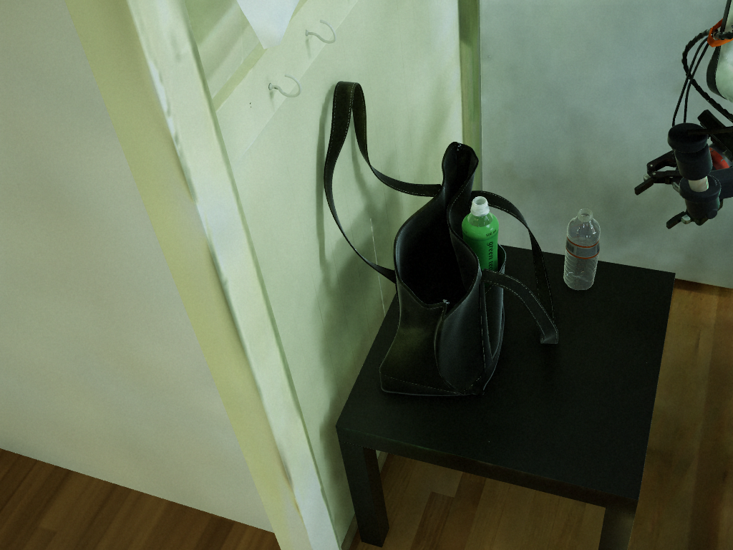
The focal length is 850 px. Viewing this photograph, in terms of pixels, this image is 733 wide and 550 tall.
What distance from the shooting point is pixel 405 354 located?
151.8 centimetres

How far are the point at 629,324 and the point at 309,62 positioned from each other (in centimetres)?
85.1

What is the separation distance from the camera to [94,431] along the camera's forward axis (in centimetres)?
190.2

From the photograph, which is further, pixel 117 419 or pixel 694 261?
pixel 694 261

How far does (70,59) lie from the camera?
109.3 centimetres

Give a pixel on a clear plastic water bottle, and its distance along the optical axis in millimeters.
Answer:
[588, 228], 1645 millimeters

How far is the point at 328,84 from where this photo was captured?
137.2 centimetres

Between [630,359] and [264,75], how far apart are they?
0.92m

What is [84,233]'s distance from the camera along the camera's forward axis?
4.469 feet

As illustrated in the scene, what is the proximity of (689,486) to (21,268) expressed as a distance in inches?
58.24

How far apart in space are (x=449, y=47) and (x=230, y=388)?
1069 mm

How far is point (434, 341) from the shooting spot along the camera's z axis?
56.80 inches

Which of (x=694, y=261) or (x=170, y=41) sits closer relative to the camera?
(x=170, y=41)

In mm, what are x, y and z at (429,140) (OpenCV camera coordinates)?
(145, -310, 1959)

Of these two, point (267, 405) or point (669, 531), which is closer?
point (267, 405)

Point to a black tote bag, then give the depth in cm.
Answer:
[432,346], 147.2 cm

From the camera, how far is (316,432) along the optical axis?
1.61 meters

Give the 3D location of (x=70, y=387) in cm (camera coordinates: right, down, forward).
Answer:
(-62.3, 23.7, 178.7)

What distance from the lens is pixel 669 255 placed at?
224.8cm
